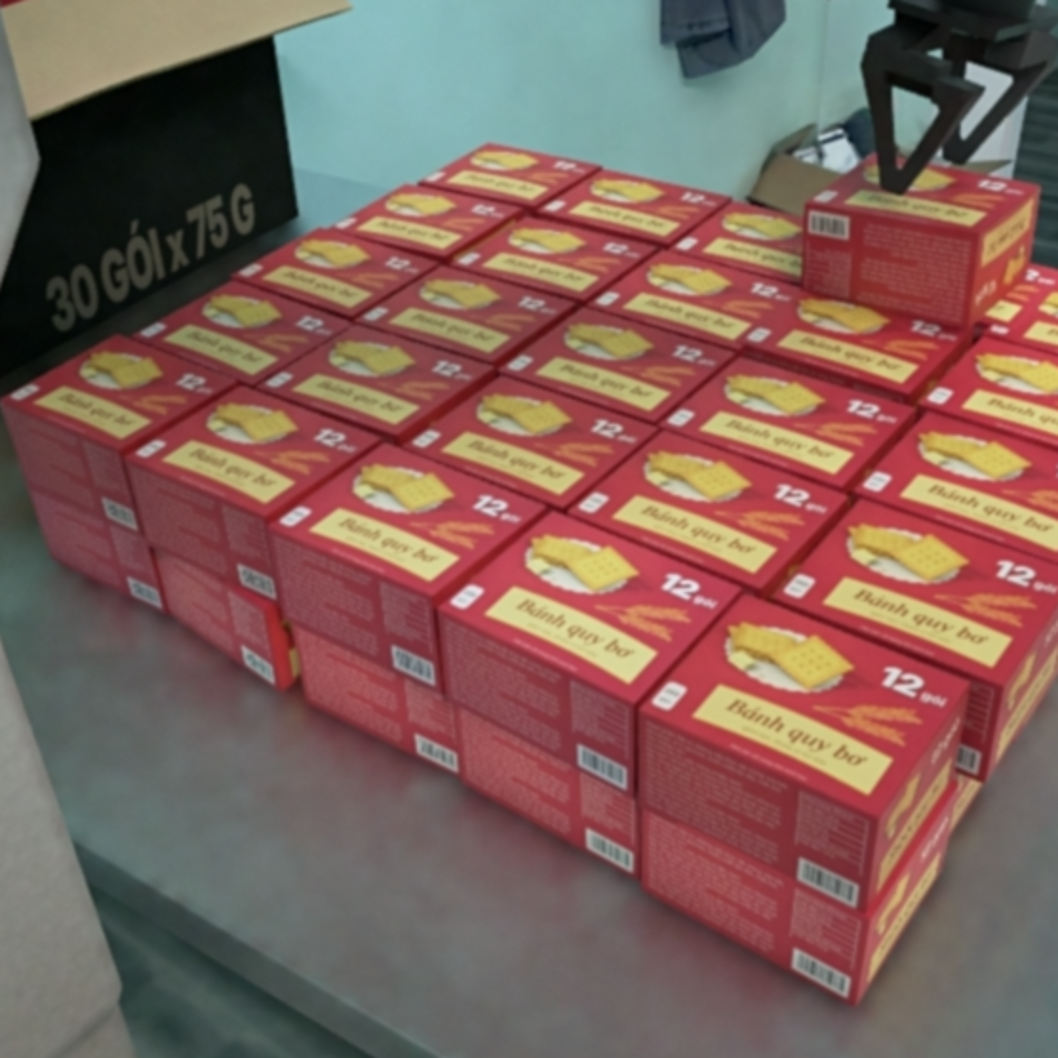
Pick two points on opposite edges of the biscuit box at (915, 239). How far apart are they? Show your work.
Actual size ≈ 14.4 cm
Edges: (803, 218), (1029, 262)
Apparent size = sqrt((1029 - 803)^2 + (262 - 218)^2) = 230 px
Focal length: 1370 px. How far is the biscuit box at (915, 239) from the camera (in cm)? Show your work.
Depth = focal length * actual size / apparent size = 1370 * 14.4 / 230 = 85.8 cm
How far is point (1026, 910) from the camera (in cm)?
62.4
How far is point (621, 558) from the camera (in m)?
0.652
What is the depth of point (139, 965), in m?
1.596
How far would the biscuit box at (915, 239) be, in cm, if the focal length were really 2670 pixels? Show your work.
Depth = focal length * actual size / apparent size = 2670 * 14.4 / 230 = 167.2 cm
